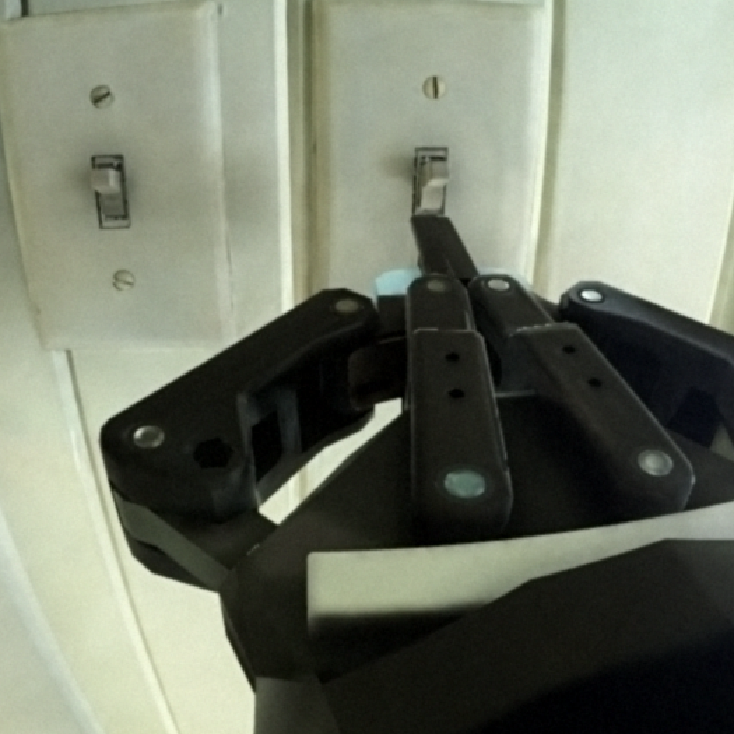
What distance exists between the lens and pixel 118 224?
189mm

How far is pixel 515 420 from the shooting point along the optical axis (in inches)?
3.89

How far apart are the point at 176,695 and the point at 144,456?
31.6 centimetres

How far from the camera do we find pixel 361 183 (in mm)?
190

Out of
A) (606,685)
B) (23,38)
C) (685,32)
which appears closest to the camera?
(606,685)

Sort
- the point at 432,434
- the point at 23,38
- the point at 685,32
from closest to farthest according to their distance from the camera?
the point at 432,434 → the point at 23,38 → the point at 685,32

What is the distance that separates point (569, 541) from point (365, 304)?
0.063 metres

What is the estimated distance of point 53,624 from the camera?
294 millimetres

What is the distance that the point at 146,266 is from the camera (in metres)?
0.198

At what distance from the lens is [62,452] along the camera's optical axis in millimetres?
237

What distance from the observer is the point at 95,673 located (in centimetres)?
31.8

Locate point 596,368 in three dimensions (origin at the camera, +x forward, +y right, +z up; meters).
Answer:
(0.097, 0.035, -0.001)

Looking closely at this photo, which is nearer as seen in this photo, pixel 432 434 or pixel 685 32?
pixel 432 434

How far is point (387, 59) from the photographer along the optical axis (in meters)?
0.171

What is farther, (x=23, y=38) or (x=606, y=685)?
(x=23, y=38)

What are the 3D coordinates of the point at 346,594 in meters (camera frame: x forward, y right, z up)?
(0.066, -0.002, -0.024)

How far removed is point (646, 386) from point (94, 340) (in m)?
0.172

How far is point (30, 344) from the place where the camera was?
0.692ft

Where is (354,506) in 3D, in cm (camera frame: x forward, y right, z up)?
(8.4, -0.1, -1.8)

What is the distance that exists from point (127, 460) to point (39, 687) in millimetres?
313

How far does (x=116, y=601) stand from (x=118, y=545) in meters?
0.041

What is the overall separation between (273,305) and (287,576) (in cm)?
14.9

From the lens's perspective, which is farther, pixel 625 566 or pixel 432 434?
pixel 432 434
